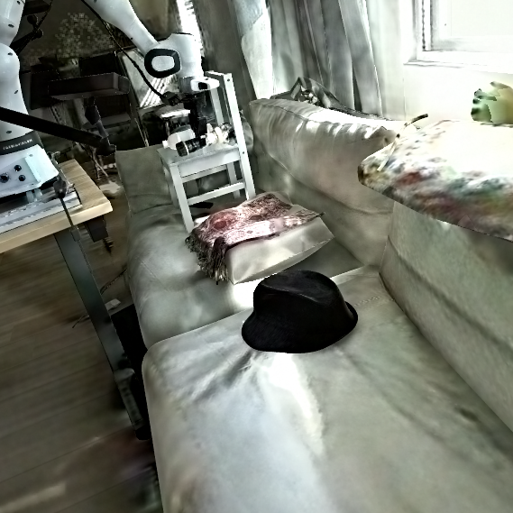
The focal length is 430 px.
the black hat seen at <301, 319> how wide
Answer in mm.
246mm
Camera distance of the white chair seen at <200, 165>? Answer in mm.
1518mm
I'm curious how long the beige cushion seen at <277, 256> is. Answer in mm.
320mm
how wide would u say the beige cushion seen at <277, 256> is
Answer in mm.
97mm
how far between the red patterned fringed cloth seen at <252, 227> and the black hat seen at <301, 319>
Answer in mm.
318mm
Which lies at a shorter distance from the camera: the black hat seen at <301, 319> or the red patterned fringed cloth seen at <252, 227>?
the black hat
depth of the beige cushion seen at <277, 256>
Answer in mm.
1170mm
